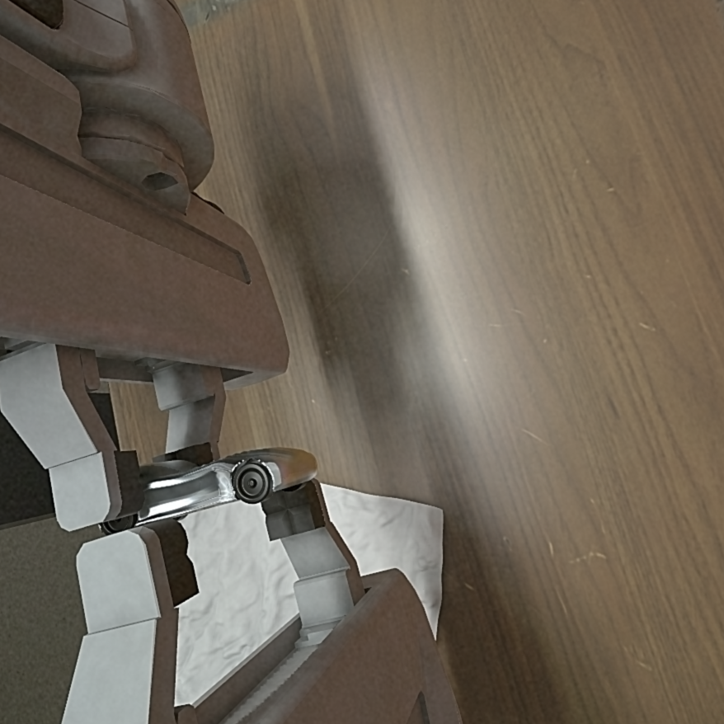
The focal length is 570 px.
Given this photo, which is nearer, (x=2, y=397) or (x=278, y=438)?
(x=2, y=397)

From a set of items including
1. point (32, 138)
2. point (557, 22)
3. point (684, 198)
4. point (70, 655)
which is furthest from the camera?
point (70, 655)

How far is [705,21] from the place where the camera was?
323mm

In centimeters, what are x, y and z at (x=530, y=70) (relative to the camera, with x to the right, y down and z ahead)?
(10.5, -18.2, 35.0)

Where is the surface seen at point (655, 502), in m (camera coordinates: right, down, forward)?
(0.161, 0.077, 0.314)

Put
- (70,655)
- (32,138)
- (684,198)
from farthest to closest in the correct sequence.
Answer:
(70,655)
(684,198)
(32,138)

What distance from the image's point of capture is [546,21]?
349 mm

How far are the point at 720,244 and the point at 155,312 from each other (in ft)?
0.987

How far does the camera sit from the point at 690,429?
12.28 inches

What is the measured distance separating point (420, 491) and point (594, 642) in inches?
4.86

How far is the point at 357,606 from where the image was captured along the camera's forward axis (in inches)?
7.68

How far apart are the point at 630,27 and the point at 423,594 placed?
14.15 inches

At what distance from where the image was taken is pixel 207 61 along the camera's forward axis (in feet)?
1.375

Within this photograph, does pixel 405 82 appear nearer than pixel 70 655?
Yes

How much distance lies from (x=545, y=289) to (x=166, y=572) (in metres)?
0.280

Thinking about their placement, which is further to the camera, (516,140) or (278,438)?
(278,438)

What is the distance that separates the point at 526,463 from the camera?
0.335m

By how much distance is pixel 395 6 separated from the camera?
0.379 meters

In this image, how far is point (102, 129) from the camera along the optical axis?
17.1cm

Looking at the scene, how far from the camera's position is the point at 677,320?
12.49 inches

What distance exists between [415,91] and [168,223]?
0.234 meters

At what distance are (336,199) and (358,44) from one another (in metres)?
0.110

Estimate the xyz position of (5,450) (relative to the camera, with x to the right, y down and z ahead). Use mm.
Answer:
(-375, 93, 593)
